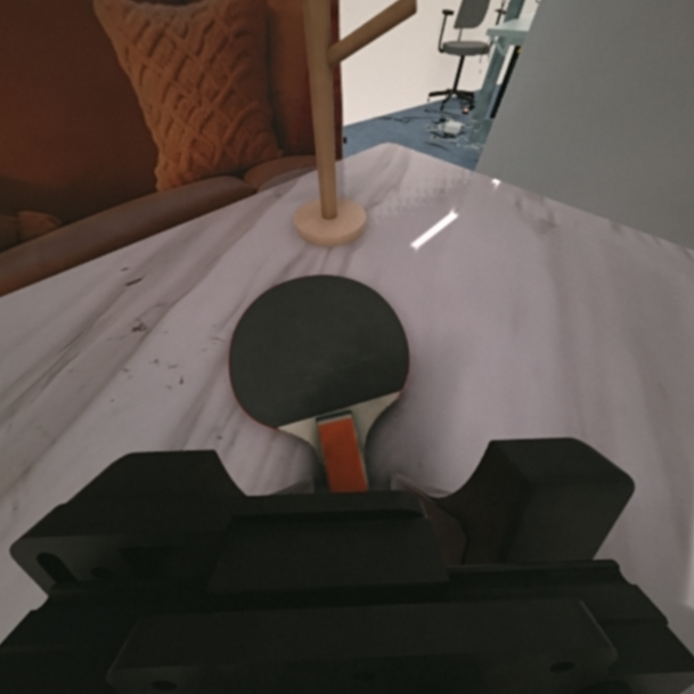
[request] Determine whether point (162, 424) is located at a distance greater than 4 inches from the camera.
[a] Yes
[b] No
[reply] a
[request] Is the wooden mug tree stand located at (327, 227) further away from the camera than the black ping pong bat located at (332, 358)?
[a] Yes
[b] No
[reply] a
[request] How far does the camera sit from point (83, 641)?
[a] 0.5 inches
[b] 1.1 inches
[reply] b
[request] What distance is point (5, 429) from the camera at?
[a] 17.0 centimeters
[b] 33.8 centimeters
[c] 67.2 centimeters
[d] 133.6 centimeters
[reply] a
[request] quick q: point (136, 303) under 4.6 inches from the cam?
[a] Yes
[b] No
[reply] b
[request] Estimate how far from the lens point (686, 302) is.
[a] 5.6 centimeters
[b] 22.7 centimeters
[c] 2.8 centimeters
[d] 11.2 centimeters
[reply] b
